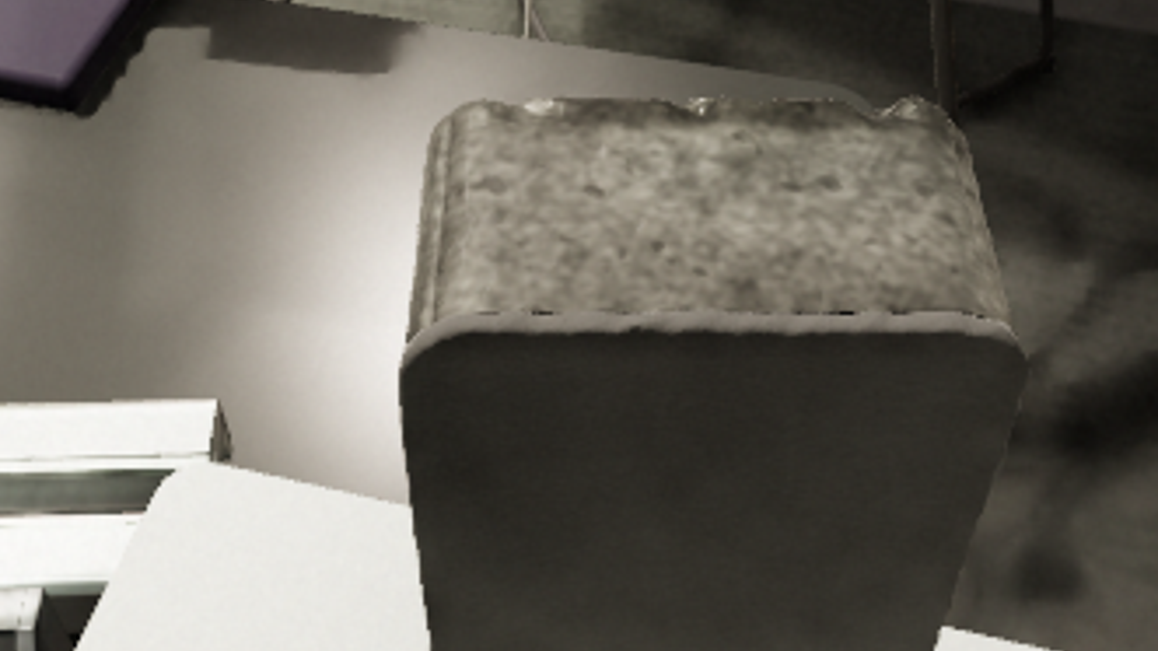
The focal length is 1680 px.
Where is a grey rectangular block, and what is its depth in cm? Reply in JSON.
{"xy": [690, 614], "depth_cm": 16.7}
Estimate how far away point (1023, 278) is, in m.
1.34
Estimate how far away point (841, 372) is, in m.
0.14
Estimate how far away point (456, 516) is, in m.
0.15
